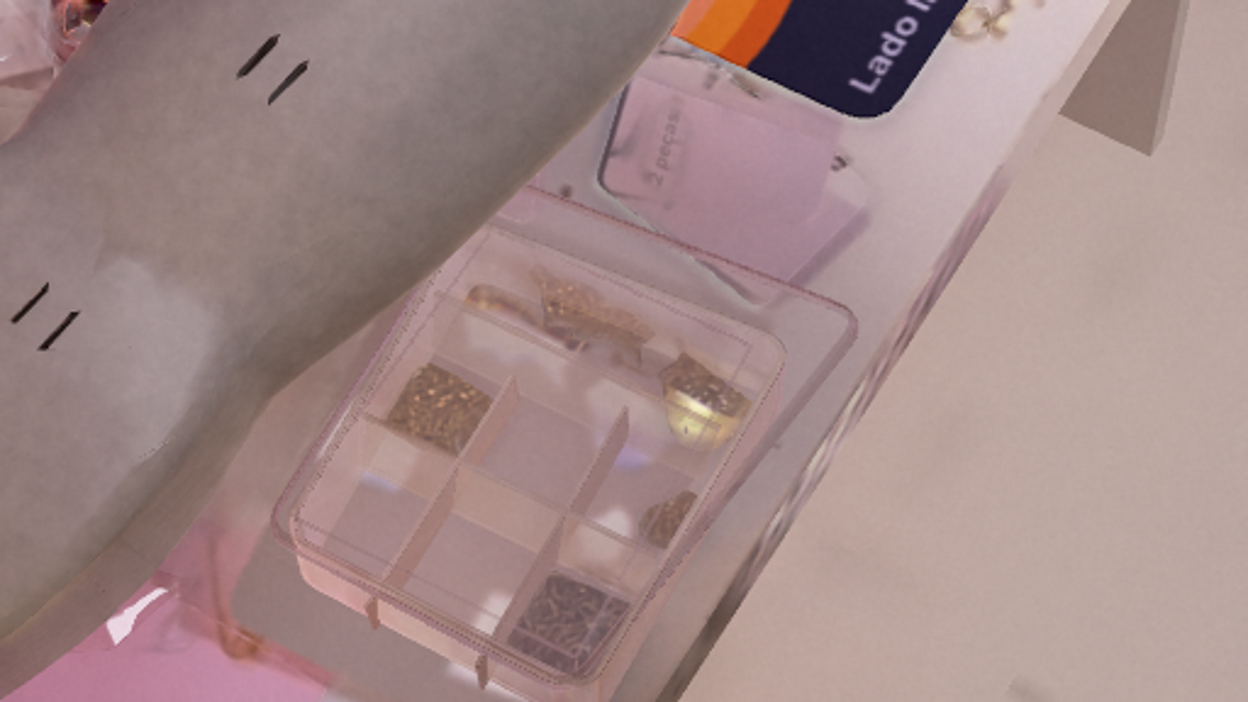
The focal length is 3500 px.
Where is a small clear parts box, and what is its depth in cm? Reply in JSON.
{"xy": [449, 513], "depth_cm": 107.9}
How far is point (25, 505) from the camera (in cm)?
77.1
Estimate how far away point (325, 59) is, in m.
0.783
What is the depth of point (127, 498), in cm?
77.4
